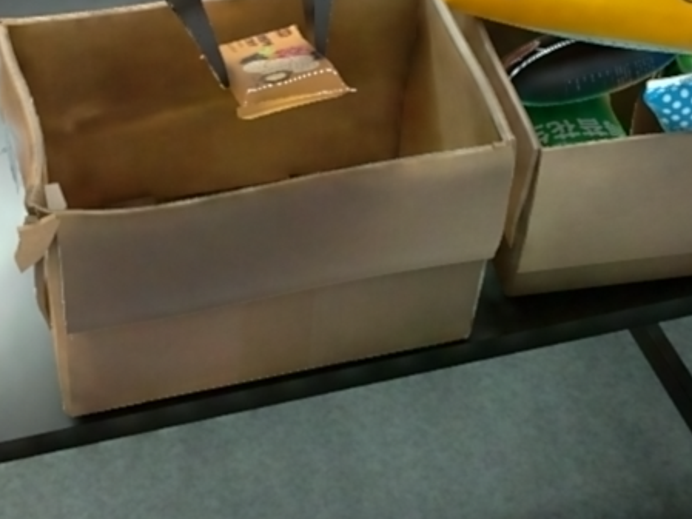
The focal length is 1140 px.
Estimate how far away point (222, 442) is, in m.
1.49
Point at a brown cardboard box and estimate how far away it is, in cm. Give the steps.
Pixel: (213, 208)
Edges: (24, 219), (516, 147)
Size in the image = √((516 − 24)² + (219 − 147)²) = 497 px
True size ≈ 27.0 cm
Distance = focal length × true size ÷ size in the image = 1140 × 27.0 ÷ 497 = 61.9 cm
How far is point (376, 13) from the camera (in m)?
0.76
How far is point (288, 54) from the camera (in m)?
0.66
